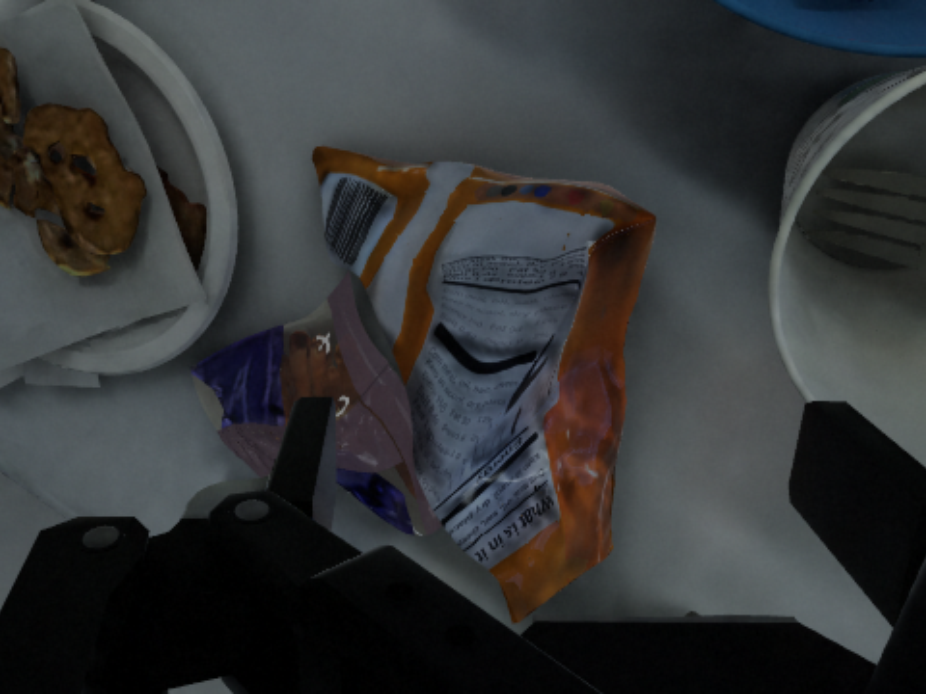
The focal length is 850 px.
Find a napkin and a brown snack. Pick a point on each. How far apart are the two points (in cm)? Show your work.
Napkin: pixel (6, 293), depth ≈ 35.0 cm
Brown snack: pixel (72, 205), depth ≈ 33.4 cm
Gap in the image plane ≈ 4.7 cm
Depth gap = 35.0 - 33.4 = 1.6 cm
Straight-line distance = √(gap in the image plane² + depth gap²) = √(4.7² + 1.6²) = 5.0 cm
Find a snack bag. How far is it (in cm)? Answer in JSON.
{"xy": [496, 386], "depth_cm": 25.3}
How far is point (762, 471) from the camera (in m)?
0.31
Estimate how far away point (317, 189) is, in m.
0.32
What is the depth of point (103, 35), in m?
0.31
